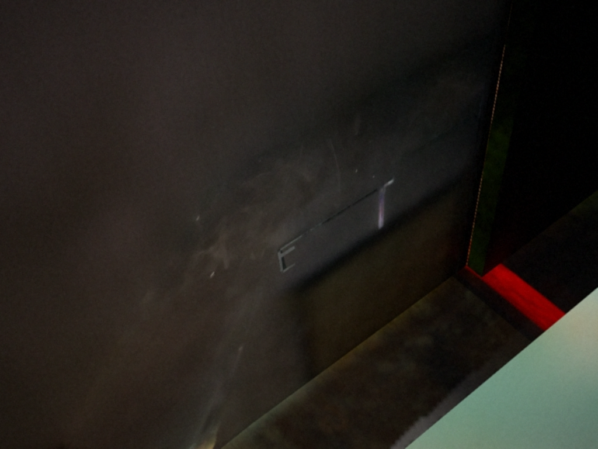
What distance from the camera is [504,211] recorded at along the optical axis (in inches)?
120.18

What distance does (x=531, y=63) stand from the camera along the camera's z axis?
95.37 inches

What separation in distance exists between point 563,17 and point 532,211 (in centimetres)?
113.2

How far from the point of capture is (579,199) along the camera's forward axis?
3.576 meters

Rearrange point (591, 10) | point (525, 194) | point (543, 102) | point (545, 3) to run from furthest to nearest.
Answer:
point (525, 194) > point (543, 102) > point (591, 10) > point (545, 3)

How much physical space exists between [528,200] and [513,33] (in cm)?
101.8

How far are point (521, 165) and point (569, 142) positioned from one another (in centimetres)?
35.5

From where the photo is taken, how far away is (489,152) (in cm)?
281.4

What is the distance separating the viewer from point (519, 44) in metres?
2.378

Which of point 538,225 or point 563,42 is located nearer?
point 563,42

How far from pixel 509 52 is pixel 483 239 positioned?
3.346ft

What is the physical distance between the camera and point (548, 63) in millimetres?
2500

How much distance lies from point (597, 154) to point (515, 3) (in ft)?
4.482

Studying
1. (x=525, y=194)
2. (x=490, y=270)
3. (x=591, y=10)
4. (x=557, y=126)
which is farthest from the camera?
(x=490, y=270)

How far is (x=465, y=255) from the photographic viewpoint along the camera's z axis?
3.342m

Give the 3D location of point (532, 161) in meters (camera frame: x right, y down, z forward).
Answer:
(1.015, -0.272, 2.930)

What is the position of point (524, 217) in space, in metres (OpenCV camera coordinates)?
(1.086, -0.035, 3.248)

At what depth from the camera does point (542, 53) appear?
243.3cm

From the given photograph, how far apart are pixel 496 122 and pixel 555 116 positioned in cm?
31.0

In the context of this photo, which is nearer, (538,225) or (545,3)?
(545,3)

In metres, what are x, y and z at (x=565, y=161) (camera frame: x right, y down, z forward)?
(1.247, -0.294, 3.159)

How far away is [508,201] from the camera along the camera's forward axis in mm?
3024

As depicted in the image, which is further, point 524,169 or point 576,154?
point 576,154
